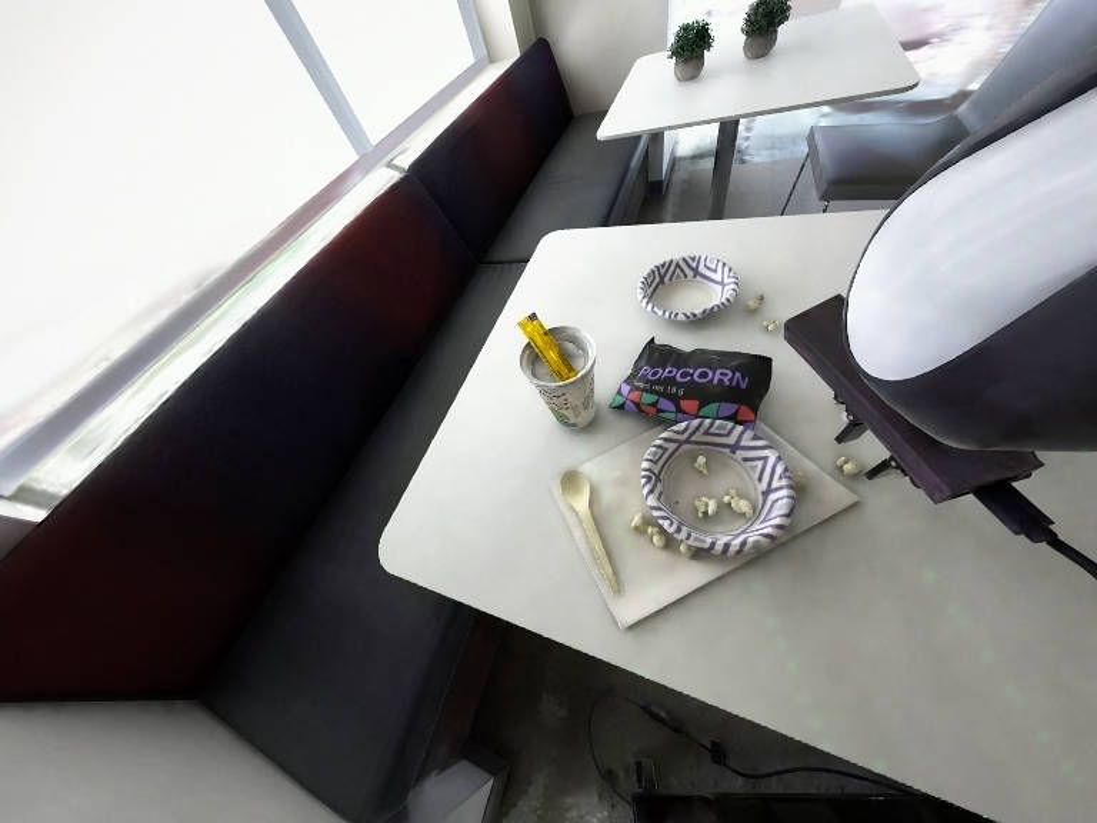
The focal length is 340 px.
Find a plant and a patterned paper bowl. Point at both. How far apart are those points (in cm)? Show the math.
Plant: at (696, 43), depth ≈ 103.8 cm
Patterned paper bowl: at (773, 510), depth ≈ 34.1 cm
Difference across the image ≈ 124.8 cm
Depth difference = 103.8 − 34.1 = 69.7 cm
Straight-line distance = √(difference across the image² + depth difference²) = √(124.8² + 69.7²) = 142.9 cm
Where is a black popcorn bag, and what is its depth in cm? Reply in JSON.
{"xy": [740, 375], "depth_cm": 40.3}
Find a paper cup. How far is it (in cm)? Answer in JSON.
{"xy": [580, 396], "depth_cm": 41.2}
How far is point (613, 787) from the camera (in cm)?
79.1
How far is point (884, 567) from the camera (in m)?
0.32
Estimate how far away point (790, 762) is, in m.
0.75
